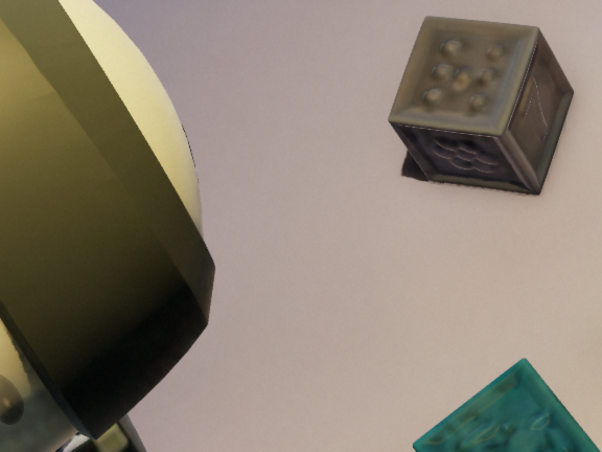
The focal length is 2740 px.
Operator: What's the z-distance of the grey block at pixel (495, 133) from the camera? Answer in cm. Return JSON.
Robot: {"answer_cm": 114.7}
Operator: I want to know how far the spot at (551, 322) is from the camera. Answer in cm. Return JSON.
Robot: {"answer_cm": 115.6}
Operator: How far off is the grey block at pixel (495, 133) from the spot at (551, 322)? Answer in cm. Return JSON.
Robot: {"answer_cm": 8.4}
Operator: Say how far the spot at (563, 252) is from the spot at (399, 364). Answer in cm. Return JSON.
Robot: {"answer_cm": 8.5}
